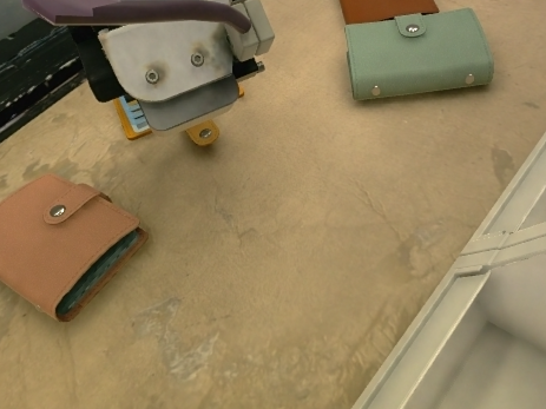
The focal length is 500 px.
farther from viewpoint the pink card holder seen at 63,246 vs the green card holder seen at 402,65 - The green card holder
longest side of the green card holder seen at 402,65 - 10.6 centimetres
